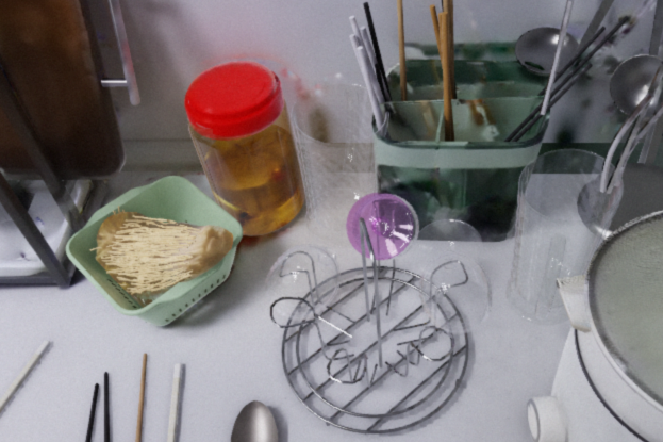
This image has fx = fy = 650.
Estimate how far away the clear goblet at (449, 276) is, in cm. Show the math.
Actual span ≈ 5.3 cm
Endpoints: (419, 283), (485, 269)
Span in pixels = √((485 - 419)² + (283 - 269)²) = 67 px
Distance from the camera = focal length × actual span / span in pixels = 650 × 5.3 / 67 = 51.4 cm
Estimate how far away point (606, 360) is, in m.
0.375
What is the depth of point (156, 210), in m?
0.638
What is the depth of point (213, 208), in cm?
60.7
